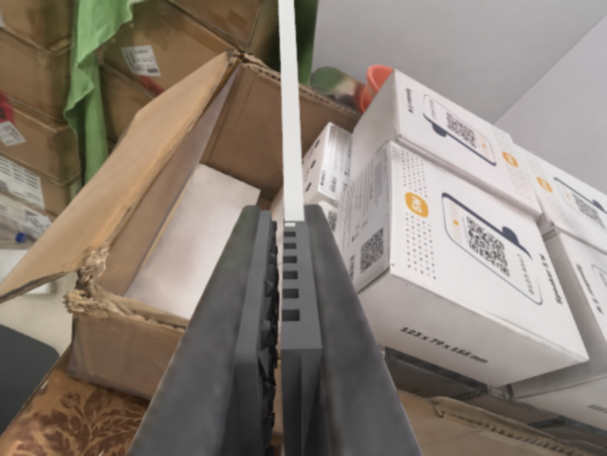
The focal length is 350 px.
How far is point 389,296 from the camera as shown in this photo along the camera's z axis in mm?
207

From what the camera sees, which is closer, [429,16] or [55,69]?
[55,69]

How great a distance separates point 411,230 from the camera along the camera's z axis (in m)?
0.219

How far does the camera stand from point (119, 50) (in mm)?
681

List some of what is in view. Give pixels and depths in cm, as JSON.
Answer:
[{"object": "white box", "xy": [485, 310], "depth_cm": 20.9}]

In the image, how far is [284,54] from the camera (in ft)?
0.243

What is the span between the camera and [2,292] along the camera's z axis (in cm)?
23.0

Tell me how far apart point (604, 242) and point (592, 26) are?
116.2 centimetres

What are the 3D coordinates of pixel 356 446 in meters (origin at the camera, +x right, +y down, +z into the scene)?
(0.004, 0.016, 0.025)

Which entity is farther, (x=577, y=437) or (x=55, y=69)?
(x=55, y=69)

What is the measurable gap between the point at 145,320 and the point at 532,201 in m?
0.327

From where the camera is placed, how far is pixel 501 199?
311mm

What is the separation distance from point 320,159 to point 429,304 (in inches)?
8.58

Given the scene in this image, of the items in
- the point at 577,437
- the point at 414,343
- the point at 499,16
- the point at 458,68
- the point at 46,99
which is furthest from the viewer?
the point at 458,68

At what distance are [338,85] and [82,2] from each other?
786 millimetres

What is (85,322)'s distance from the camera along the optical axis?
20.3 cm

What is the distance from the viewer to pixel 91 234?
0.210 m

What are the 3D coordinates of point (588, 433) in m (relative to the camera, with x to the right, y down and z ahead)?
(0.248, 0.178, 0.308)
